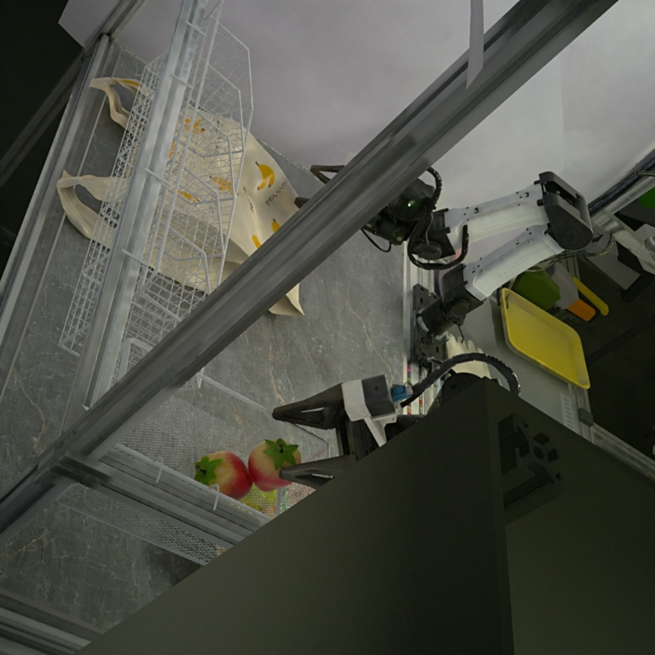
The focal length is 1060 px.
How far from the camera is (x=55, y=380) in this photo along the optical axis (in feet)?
4.817

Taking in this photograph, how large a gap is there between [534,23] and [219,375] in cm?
113.8

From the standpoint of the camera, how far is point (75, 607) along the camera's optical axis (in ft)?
4.276

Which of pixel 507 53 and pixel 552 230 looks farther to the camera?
pixel 552 230

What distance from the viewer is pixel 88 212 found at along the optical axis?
1660mm

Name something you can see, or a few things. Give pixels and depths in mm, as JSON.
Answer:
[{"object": "white wire rack", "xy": [223, 247], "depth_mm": 1345}, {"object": "yellow tray", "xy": [523, 323], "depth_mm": 2413}, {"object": "white mesh basket", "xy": [220, 494], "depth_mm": 1024}]

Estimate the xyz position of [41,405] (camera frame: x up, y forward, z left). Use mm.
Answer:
(-105, 1430, 385)

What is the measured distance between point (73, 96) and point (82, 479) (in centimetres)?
116.7

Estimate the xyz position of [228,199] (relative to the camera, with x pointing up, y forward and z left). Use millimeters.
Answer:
(173, 1433, 134)

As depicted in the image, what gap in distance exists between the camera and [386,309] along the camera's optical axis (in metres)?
2.094

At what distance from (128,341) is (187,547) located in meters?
0.494

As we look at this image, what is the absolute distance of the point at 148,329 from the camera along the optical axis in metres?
1.637

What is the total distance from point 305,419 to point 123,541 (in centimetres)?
39.1

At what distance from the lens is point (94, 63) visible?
1.923 metres

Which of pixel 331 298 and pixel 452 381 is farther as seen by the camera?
pixel 331 298

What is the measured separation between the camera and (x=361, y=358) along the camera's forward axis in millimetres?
1953

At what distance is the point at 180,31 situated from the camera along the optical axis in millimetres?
1405

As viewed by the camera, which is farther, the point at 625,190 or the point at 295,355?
the point at 625,190
